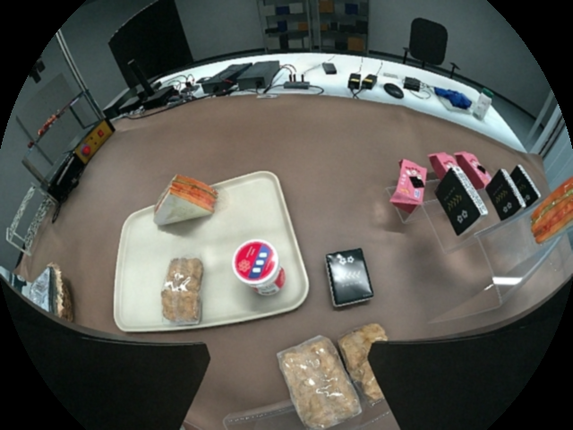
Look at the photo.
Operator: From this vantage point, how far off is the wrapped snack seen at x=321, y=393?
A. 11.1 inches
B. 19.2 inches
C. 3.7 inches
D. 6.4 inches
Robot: D
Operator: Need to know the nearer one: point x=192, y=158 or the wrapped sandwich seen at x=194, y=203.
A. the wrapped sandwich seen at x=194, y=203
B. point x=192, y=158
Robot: A
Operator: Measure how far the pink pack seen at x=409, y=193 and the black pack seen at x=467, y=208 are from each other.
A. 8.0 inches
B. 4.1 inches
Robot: B
